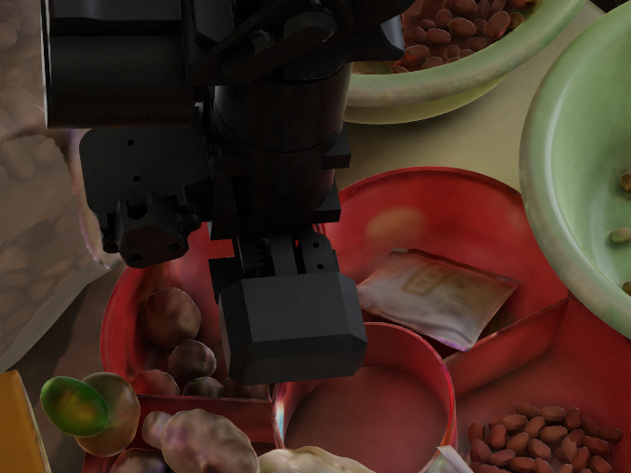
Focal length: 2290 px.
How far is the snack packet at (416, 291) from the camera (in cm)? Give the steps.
True size ≈ 6.6 cm
Edge pixels: (369, 277), (492, 316)
Size in the image = √((492 - 369)² + (316 - 277)²) = 129 px
Distance from the camera = focal length · true size / size in the image = 2290 · 6.6 / 129 = 117.2 cm
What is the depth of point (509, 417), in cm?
113.5
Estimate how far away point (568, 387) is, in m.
1.154
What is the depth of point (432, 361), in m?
1.124
